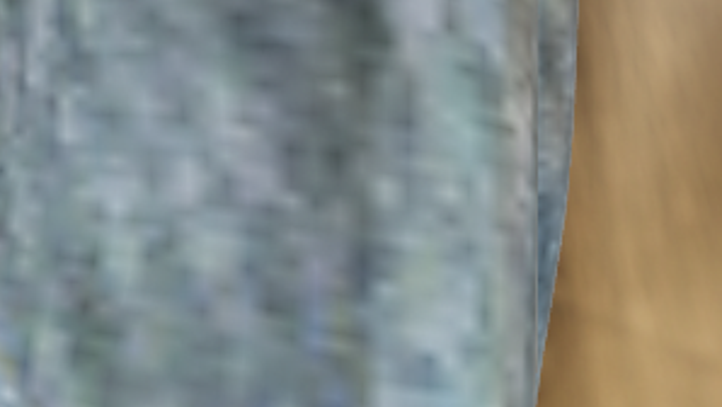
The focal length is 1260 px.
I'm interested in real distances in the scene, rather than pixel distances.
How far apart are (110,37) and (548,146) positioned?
35mm

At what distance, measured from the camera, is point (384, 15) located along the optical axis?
8.3 cm

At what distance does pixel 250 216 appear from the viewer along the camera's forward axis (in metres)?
0.087

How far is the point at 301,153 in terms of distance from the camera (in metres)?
0.085

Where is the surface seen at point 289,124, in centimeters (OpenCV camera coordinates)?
(-0.5, -0.5, 8.5)

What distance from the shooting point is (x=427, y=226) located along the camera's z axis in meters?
0.085

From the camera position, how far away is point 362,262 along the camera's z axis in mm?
84

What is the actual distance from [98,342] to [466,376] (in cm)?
2.7

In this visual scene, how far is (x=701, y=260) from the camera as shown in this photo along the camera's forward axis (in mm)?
118

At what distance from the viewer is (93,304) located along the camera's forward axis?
92 millimetres

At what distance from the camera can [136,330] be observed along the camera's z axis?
9.0 centimetres

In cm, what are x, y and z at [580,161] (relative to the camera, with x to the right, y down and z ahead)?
(2.0, -0.4, 12.1)

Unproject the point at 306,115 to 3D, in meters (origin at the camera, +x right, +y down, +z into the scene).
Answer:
(-0.004, -0.006, 0.084)

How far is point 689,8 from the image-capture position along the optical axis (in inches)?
4.63

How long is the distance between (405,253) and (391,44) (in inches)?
0.54
